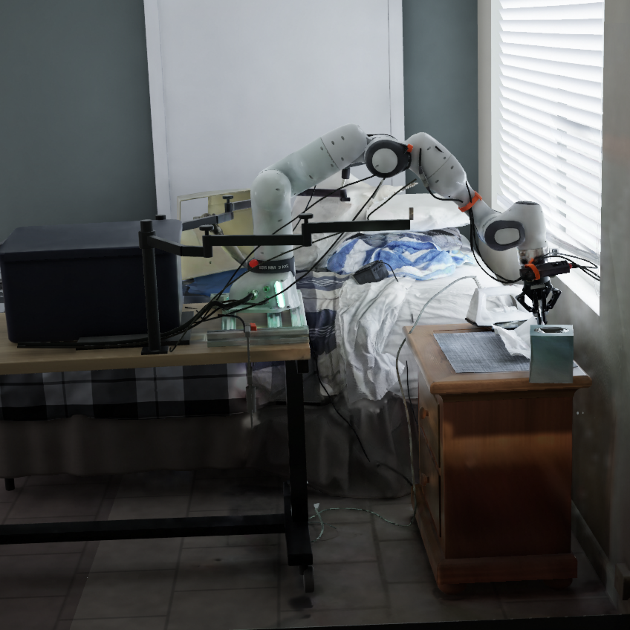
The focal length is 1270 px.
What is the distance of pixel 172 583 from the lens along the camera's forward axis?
363.4cm

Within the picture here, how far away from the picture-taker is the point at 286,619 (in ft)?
11.14

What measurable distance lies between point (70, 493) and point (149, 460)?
33.5 centimetres

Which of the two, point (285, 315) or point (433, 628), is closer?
point (433, 628)

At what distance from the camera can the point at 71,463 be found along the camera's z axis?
4.24 metres

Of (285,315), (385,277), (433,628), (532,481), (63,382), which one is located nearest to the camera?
(433,628)

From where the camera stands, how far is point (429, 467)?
3.71 metres

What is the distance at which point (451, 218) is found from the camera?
4.66m

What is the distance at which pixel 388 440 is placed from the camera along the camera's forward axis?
4.24 meters

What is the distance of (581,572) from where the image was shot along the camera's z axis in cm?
361.9

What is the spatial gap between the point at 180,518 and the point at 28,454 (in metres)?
0.74

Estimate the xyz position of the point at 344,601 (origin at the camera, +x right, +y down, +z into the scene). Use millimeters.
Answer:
(81, 788, 3487)

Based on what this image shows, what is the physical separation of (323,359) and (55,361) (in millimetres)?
1090

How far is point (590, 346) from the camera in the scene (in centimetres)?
362.8

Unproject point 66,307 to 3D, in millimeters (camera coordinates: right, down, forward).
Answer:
(-683, -19, 3472)

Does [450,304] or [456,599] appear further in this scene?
[450,304]

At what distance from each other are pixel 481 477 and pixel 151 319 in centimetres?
98.2
